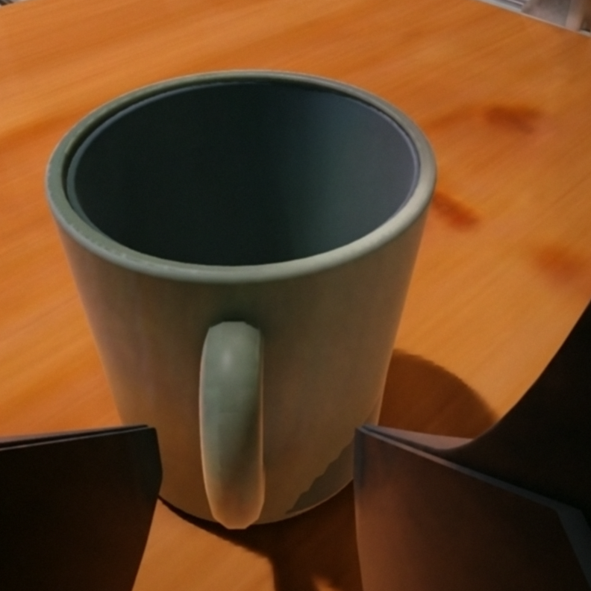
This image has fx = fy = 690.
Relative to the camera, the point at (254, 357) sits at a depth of 4.6in.
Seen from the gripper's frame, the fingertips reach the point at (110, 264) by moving 1.0in left, 0.9in up and 0.8in forward.
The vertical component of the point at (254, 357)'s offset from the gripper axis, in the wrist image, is 0.5in up.
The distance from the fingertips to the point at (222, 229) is 3.7in.
